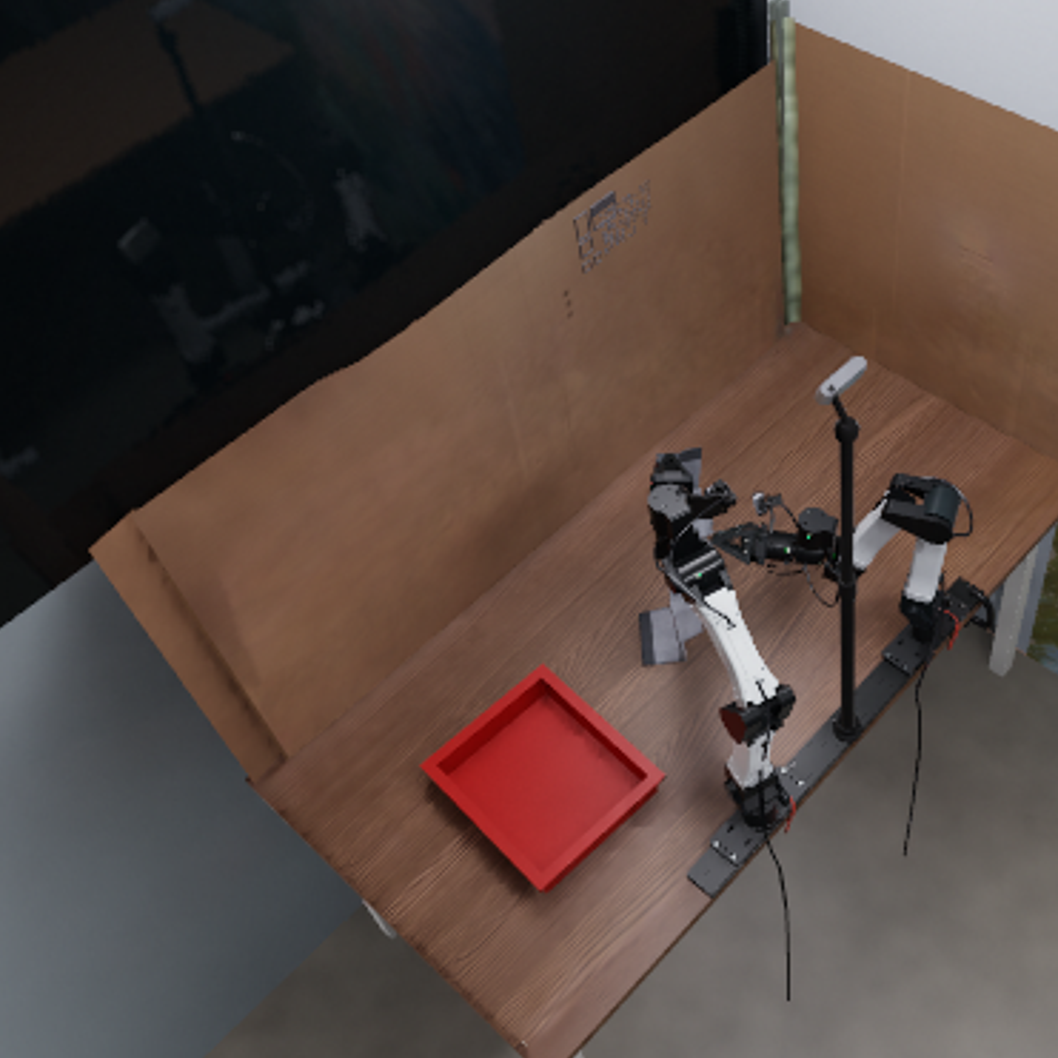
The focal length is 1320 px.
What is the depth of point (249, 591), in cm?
222.6
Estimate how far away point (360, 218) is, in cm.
208.9
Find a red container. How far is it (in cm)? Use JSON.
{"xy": [568, 762], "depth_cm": 247.8}
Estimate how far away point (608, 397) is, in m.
2.738
